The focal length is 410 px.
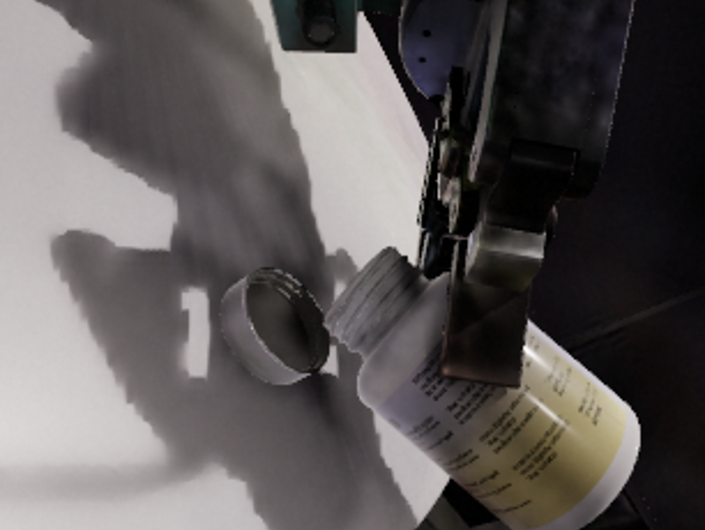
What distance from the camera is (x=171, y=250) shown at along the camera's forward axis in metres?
0.136

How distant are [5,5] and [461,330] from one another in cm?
15.3

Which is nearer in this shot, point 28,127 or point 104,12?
point 28,127

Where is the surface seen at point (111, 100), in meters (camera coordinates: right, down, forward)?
(-0.074, -0.049, 0.152)

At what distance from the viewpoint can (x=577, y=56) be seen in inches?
3.52

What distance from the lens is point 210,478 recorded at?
0.336 ft

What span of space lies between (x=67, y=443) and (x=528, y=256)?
0.107 m

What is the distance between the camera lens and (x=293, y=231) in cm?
20.0

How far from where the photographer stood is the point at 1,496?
7.3 cm

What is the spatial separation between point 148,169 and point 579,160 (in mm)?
127

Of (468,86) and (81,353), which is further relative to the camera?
(468,86)

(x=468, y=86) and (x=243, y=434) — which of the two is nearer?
(x=243, y=434)

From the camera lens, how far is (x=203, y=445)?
0.348ft

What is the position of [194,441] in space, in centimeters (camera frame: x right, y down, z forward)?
(-3.9, 4.6, 10.5)

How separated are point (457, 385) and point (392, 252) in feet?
0.152

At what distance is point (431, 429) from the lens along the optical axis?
0.356 ft

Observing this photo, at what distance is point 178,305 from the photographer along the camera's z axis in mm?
126
